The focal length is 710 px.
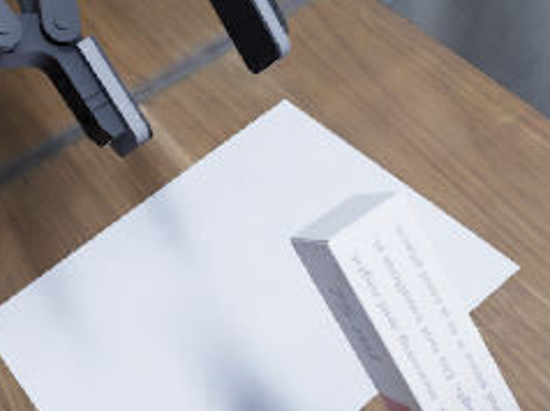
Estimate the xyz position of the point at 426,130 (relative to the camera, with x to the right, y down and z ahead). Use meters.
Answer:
(0.107, -0.052, 0.520)

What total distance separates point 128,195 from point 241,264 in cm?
11.0

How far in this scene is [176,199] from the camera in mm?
506

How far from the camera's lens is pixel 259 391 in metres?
0.408

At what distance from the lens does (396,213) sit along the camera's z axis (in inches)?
8.41

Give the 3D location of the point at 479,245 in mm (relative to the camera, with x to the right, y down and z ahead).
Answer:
(128, 27, 454)

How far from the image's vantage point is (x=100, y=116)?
9.15 inches

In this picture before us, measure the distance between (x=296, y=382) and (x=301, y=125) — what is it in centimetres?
20.6

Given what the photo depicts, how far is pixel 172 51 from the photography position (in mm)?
607

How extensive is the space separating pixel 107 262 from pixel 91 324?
4.9 cm

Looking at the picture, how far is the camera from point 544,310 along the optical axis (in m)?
0.423

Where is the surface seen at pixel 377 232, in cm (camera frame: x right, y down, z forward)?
(3.0, 0.8, 21.1)

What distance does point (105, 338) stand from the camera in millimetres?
441

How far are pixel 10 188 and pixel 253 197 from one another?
0.191m

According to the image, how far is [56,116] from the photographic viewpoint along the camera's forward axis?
22.67 inches

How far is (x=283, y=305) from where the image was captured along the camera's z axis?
0.442 m
